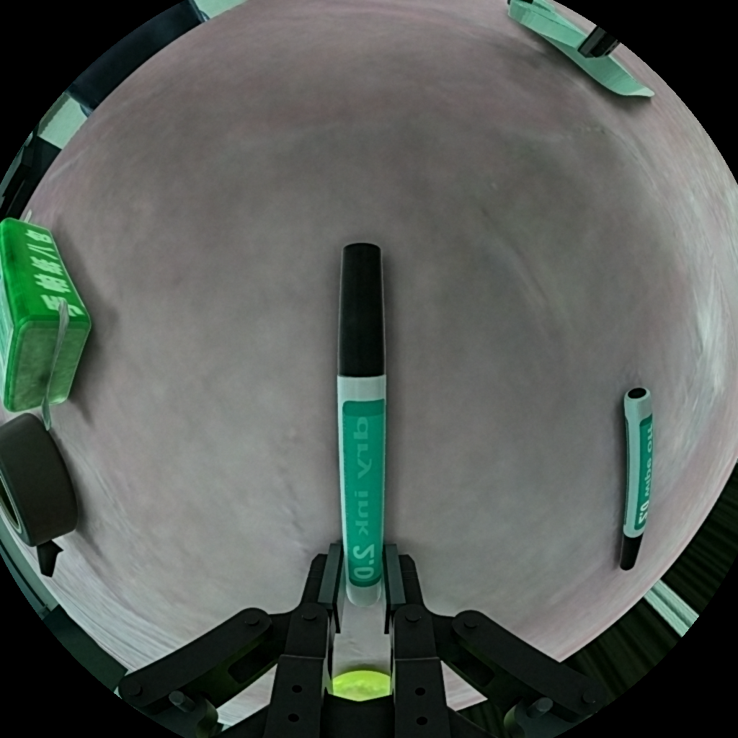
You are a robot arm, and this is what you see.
The estimated depth of the marker pen at (x=356, y=415) from the camera is 8.9 cm.
The segment joining the surface at (x=310, y=605) and the marker pen at (x=356, y=415) has a length of 6.8 cm.
Weighing the surface at (x=64, y=372) against the surface at (x=326, y=615) for camera distance, the nearer is the surface at (x=326, y=615).
From the lens, the surface at (x=285, y=674) is about 3.9 cm away.
In this image, the depth of the surface at (x=369, y=450) is roughly 9.1 cm.
The camera's distance to the surface at (x=310, y=605) comes out to 7.0 cm.
Relative to the camera, the surface at (x=339, y=405) sits at a depth of 9.3 cm.
Measured in 3D, the distance from the surface at (x=285, y=674) to the surface at (x=64, y=372) is 17.2 cm.
